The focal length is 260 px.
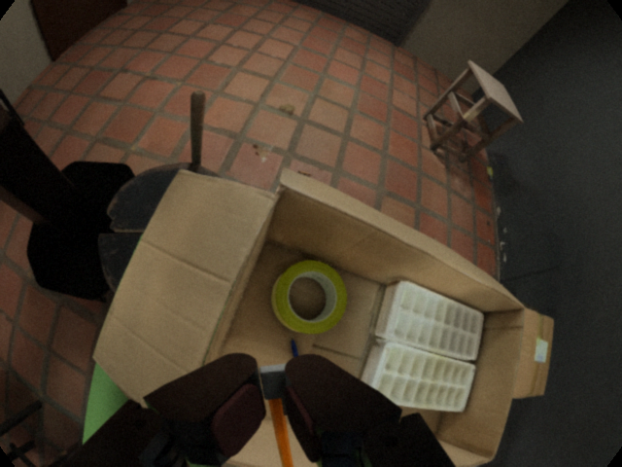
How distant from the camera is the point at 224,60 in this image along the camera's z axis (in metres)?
1.44

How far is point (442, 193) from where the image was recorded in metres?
1.61

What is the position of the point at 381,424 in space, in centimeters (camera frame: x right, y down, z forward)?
(2.3, 6.2, 6.6)

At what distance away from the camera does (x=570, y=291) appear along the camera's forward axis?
3.099ft

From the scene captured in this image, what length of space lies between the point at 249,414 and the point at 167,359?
16.8cm

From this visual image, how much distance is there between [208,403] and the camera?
0.08 meters

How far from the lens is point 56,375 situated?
2.108ft

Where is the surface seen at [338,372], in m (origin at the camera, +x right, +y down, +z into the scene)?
(0.012, 0.058, 0.098)

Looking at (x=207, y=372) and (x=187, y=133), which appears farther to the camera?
(x=187, y=133)

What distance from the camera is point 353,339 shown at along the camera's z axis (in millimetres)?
421

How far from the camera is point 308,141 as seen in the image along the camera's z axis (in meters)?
1.40

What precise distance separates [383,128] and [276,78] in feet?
2.62

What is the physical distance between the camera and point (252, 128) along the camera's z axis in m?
1.32

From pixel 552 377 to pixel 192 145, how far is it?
1.89 m

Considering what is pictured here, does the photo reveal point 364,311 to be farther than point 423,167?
No

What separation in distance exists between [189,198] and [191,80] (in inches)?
59.27
